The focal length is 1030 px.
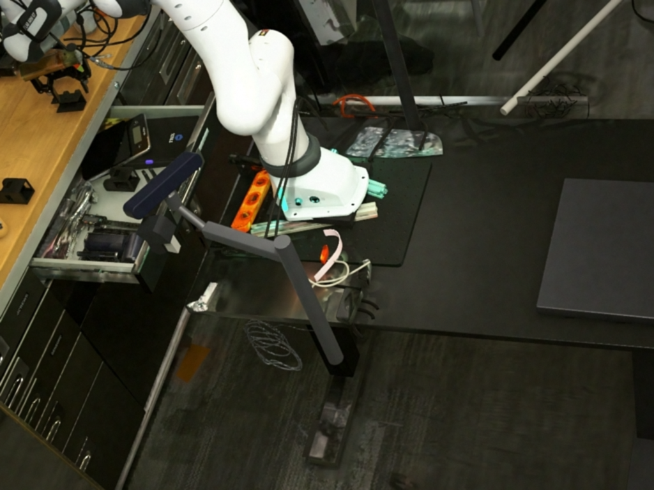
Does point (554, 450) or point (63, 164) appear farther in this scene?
point (554, 450)

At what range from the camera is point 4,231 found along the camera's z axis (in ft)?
7.734

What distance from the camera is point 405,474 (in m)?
2.773

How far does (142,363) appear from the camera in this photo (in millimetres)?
2890

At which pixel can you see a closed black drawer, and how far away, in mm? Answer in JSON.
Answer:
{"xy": [19, 318], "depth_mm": 2369}

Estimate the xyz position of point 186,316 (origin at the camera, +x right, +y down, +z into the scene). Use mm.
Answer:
(-425, 218, 3116)

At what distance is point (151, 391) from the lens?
2962 mm

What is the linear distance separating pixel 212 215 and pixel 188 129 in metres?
0.656

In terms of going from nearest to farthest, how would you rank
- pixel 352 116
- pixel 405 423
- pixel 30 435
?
pixel 30 435 → pixel 405 423 → pixel 352 116

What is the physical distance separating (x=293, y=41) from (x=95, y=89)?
3.550 ft

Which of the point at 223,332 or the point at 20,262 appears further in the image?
the point at 223,332

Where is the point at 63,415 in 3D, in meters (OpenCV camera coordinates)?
(-0.649, 0.421, 2.532)

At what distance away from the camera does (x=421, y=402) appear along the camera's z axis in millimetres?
2899

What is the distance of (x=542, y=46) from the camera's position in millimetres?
3681

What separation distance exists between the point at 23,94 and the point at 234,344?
100.7cm

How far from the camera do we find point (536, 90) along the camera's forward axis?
11.651 feet

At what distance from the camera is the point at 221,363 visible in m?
3.168

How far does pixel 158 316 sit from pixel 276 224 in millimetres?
1043

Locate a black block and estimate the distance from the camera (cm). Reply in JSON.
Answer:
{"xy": [21, 194], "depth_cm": 239.0}
